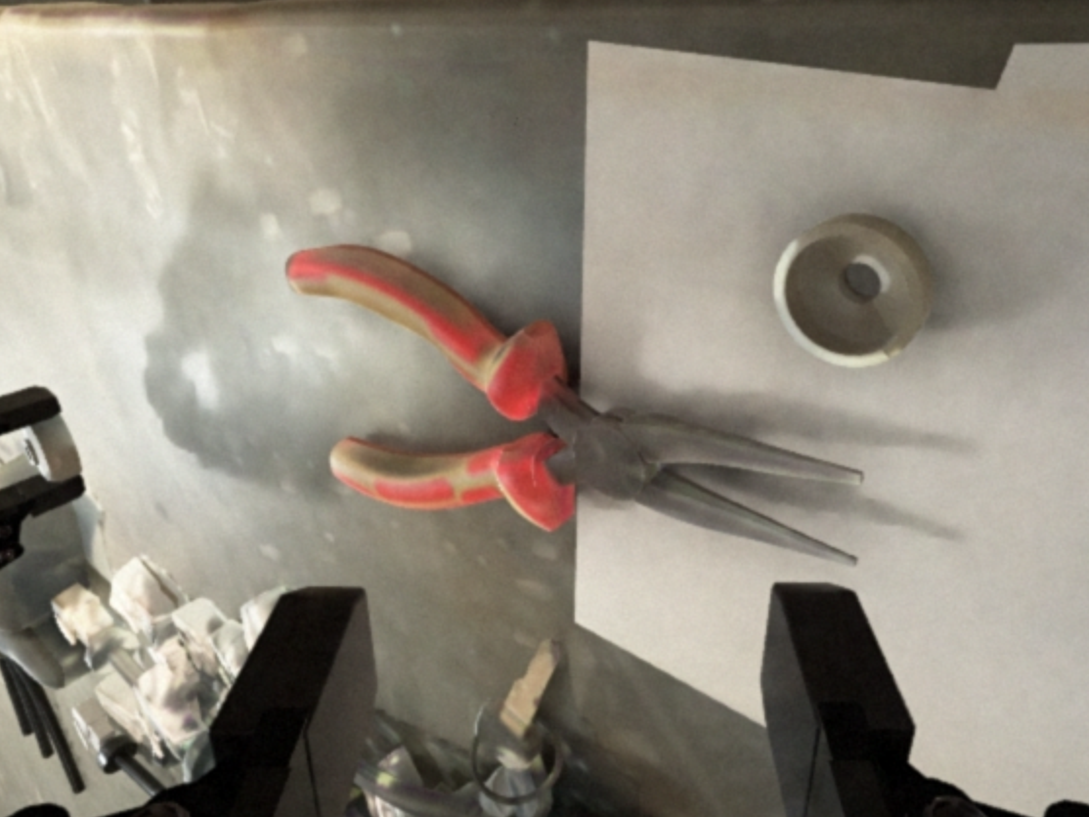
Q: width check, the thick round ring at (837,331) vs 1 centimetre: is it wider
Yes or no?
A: Yes
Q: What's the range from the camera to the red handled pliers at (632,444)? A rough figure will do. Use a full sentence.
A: The depth of the red handled pliers at (632,444) is 17 centimetres.
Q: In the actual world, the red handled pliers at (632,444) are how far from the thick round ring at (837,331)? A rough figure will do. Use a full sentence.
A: In the real scene, the red handled pliers at (632,444) and the thick round ring at (837,331) are separated by 5 centimetres, point to point.
